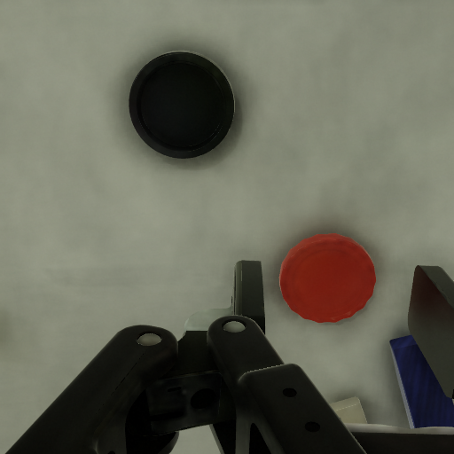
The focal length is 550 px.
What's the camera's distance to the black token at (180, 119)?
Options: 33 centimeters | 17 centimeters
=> 17 centimeters
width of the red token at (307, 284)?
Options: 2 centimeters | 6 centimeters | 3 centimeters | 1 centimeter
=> 3 centimeters
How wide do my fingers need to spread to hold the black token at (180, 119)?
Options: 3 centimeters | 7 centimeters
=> 3 centimeters
